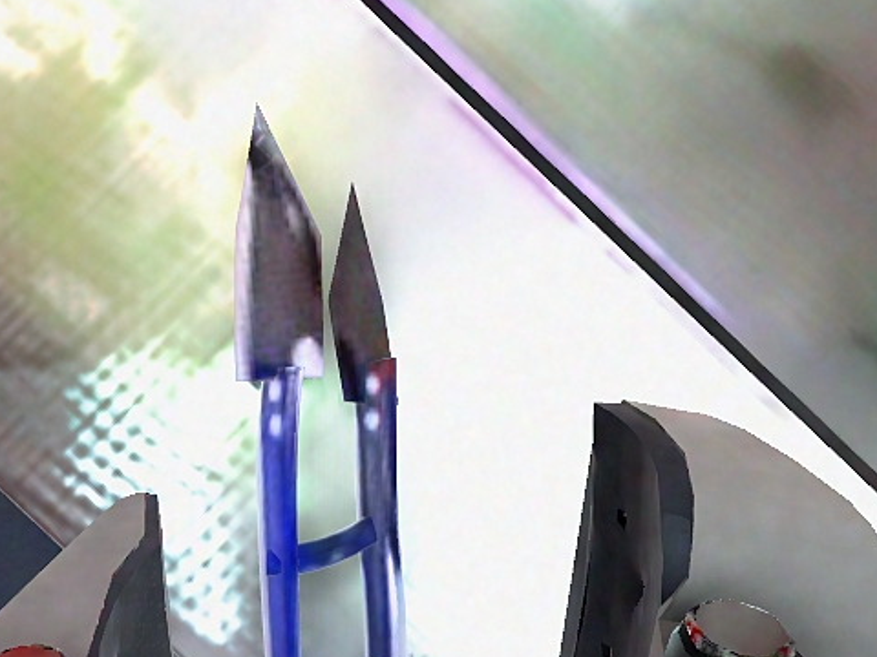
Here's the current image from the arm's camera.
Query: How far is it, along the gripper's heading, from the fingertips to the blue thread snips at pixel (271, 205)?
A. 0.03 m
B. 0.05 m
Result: B
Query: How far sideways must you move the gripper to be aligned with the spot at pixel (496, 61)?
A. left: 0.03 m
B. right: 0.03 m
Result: B
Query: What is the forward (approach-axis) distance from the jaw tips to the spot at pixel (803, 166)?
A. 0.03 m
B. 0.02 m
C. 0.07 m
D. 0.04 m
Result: C
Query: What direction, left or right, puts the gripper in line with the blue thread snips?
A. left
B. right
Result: A
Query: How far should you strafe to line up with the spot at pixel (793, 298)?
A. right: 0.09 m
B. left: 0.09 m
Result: A
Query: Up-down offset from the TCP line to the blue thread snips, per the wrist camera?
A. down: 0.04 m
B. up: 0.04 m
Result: B
